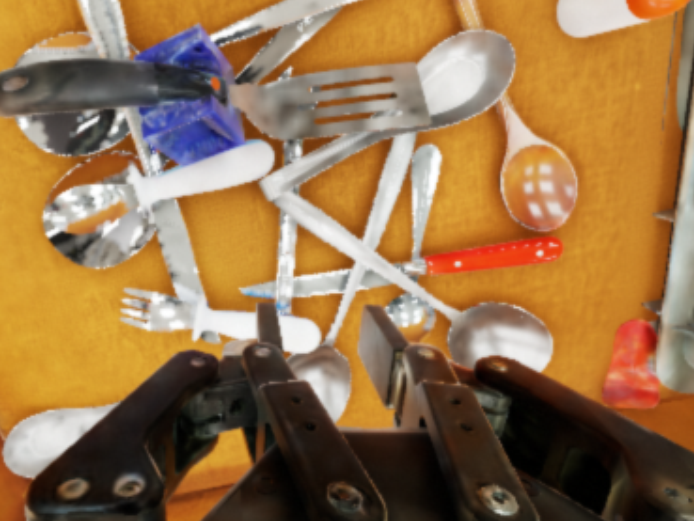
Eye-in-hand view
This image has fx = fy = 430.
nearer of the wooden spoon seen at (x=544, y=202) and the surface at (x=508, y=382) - The surface at (x=508, y=382).
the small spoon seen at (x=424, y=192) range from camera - 29.7 centimeters.
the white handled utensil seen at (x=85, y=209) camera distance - 20.9 centimeters.
